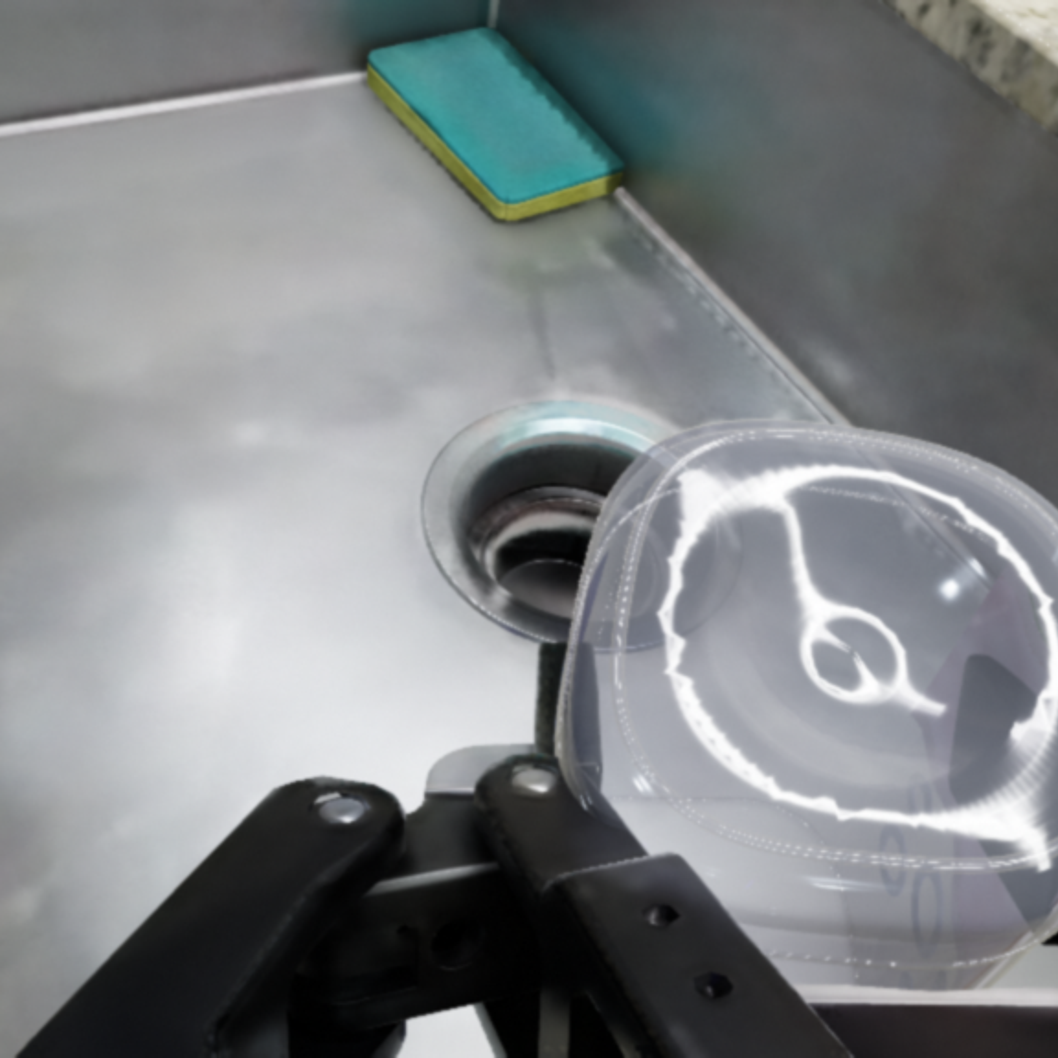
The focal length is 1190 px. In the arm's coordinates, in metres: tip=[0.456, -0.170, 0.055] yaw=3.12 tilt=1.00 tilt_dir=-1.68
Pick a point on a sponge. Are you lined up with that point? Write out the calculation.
Sponge: at (485, 127)
Going straight down, the gripper lands at: (598, 1005)
Gap right in the image ≈ -0.046 m
Gap up in the image ≈ 0.388 m
Image right, in the arm's axes = (cos(yaw), sin(yaw)) = (cos(3.12), sin(3.12)) = (-1.000, 0.022)
Image up, in the arm's axes = (-sin(yaw), cos(yaw)) = (-0.022, -1.000)
Move = gap right × image right + gap up × image up = -0.046 × (-1.000, 0.022) + 0.388 × (-0.022, -1.000) = (0.037, -0.389) m
Goal = tip + move = (0.456, -0.170) + (0.037, -0.389) = (0.493, -0.559) m
Distance to move = √(0.037² + (-0.389)²) = 0.391 m
Lined up (within 0.02 m)? 0.391 ≥ 0.02, so no
